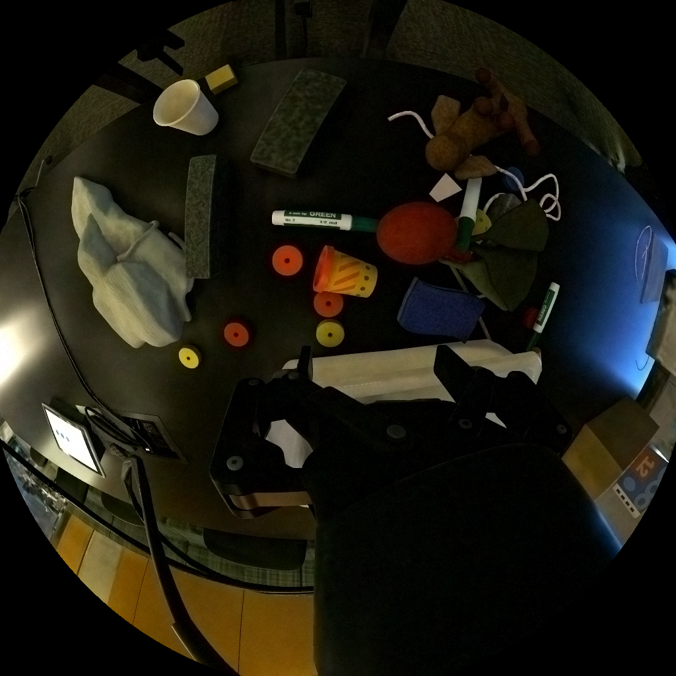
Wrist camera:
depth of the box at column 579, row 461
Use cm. Approx. 51 cm
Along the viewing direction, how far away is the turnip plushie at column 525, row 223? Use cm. Approx. 17 cm
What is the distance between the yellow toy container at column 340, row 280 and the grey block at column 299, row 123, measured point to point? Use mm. Approx. 172 mm
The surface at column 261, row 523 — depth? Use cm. Approx. 61 cm
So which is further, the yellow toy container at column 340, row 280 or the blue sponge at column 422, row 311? The blue sponge
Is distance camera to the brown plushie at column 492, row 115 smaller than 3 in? No
